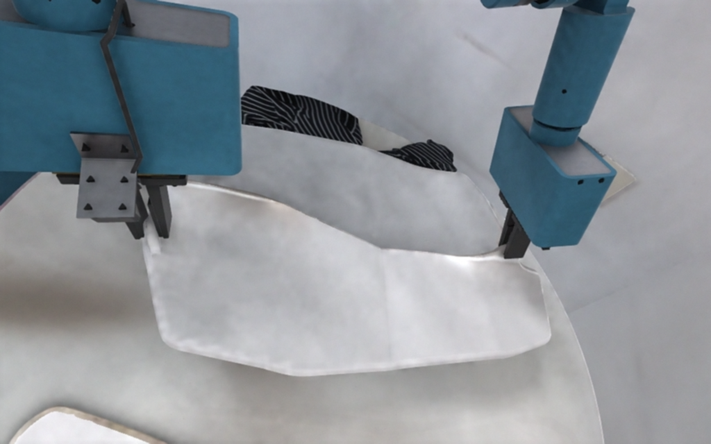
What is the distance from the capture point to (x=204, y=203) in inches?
12.96

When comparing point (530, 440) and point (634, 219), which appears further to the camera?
point (634, 219)

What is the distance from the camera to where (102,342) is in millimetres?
318

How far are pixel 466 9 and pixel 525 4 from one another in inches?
20.87

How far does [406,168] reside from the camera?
60.7 cm

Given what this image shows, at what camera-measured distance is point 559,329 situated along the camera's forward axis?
0.573 meters

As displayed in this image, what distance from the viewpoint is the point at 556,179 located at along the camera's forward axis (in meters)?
0.291

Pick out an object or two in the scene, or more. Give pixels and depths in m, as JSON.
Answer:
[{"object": "folded white cloth", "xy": [487, 305], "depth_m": 0.391}]

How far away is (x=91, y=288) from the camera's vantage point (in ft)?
1.114

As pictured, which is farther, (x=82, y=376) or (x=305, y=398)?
(x=305, y=398)

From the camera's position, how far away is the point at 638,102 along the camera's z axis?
0.643 metres

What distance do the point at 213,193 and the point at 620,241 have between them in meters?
0.900

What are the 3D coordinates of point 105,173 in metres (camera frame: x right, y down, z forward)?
(-0.140, -0.027, 0.191)

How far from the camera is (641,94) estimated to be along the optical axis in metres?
0.635

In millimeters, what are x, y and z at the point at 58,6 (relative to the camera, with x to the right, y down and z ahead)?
(-121, -88, 138)

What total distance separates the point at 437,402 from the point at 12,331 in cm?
43.4

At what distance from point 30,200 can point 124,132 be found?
287 mm

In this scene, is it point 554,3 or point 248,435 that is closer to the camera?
point 554,3
